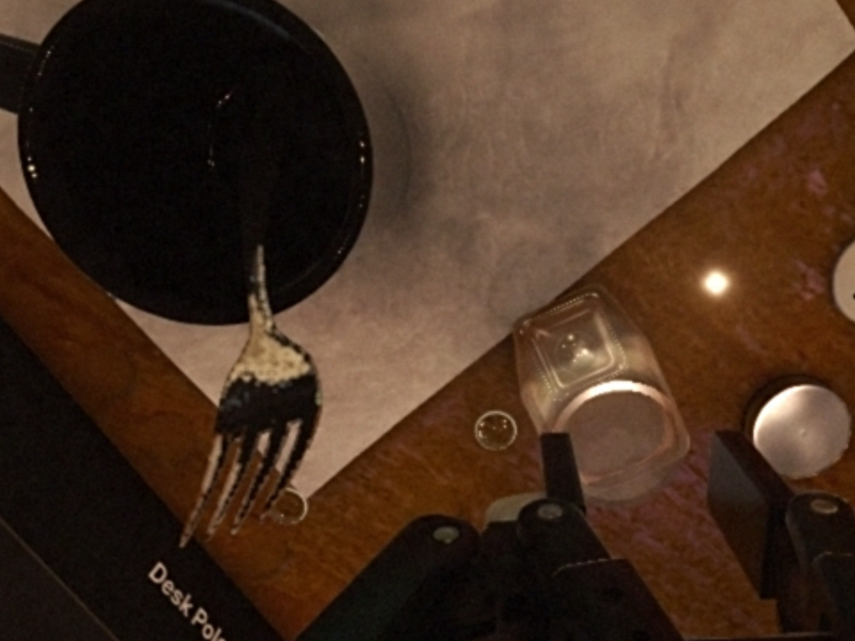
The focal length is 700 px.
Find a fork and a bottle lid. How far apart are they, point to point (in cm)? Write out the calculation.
Fork: pixel (282, 376), depth ~ 16.5 cm
Bottle lid: pixel (773, 415), depth ~ 28.5 cm
Difference across the image ~ 16.0 cm
Depth difference = 28.5 - 16.5 = 12.0 cm
Straight-line distance = sqrt(difference across the image**2 + depth difference**2) = sqrt(16.0**2 + 12.0**2) = 20.0 cm
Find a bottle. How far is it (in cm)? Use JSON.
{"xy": [615, 435], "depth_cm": 23.9}
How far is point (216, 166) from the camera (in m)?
0.253
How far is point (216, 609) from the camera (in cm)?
28.6
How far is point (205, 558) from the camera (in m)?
0.298
